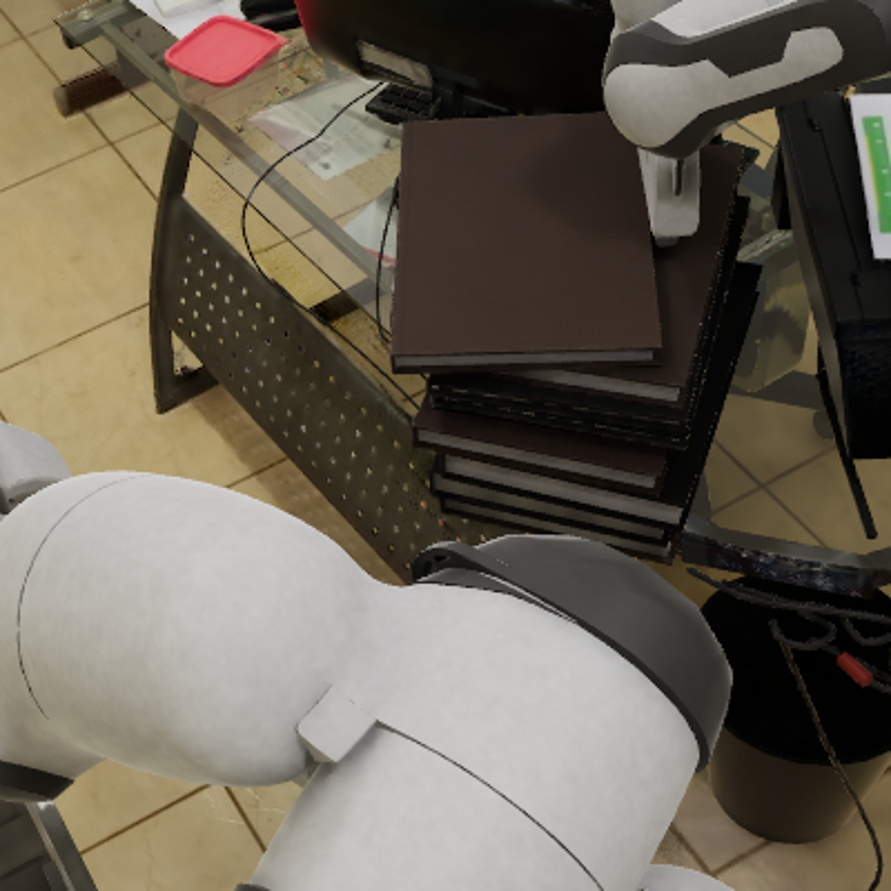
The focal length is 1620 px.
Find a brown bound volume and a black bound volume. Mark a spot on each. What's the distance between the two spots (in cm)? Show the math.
Brown bound volume: at (491, 261), depth ≈ 136.2 cm
Black bound volume: at (638, 433), depth ≈ 132.0 cm
Difference in the image plane ≈ 18.4 cm
Depth difference = 136.2 - 132.0 = 4.2 cm
Straight-line distance = sqrt(difference in the image plane^2 + depth difference^2) = sqrt(18.4^2 + 4.2^2) = 18.9 cm
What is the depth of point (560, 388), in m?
1.321
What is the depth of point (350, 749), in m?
0.528
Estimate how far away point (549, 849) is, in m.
0.502
